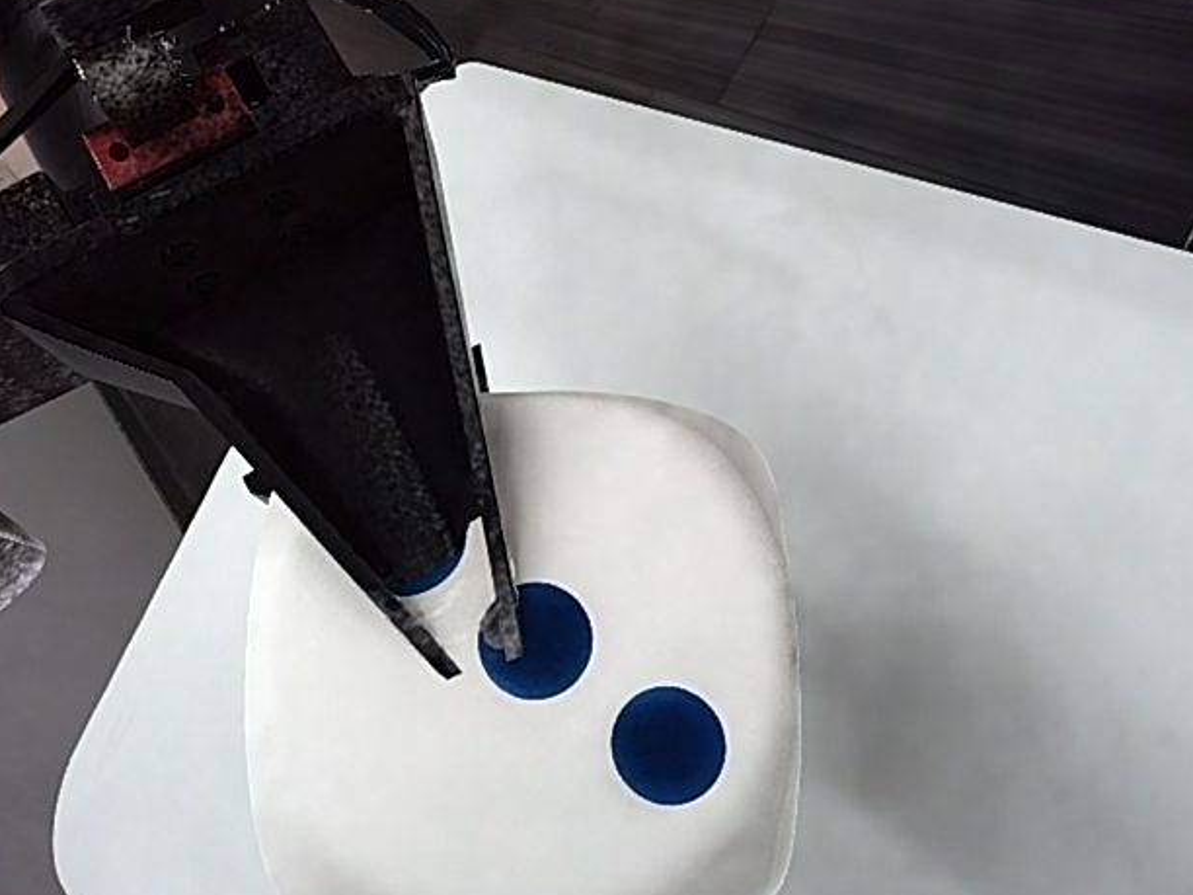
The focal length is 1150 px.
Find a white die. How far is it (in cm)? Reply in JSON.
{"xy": [597, 841], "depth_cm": 16.0}
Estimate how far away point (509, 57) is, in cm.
182.6
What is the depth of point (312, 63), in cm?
15.4
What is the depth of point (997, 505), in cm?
29.8
